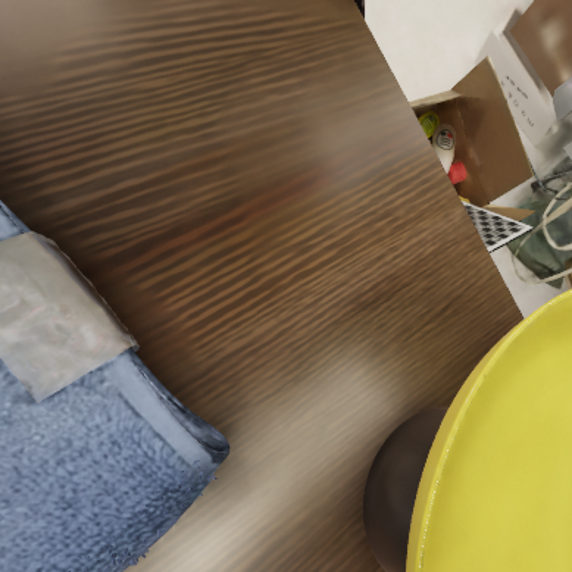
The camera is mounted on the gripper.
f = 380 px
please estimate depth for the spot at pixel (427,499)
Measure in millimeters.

The z-distance from the camera to the spot at pixel (427,499) is 79 mm.

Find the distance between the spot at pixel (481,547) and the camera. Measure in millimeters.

The camera sees the spot at pixel (481,547) at a depth of 95 mm.

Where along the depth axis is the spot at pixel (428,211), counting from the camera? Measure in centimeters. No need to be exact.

Measured from the camera, the spot at pixel (428,211) is 20 cm away.

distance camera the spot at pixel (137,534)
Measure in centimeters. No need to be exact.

The camera is separated from the spot at pixel (137,534) by 13 cm.

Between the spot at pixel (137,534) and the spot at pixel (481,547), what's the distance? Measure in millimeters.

distance from the spot at pixel (137,534) to the spot at pixel (481,547) is roughly 111 mm

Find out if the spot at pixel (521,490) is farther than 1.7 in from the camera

Yes.

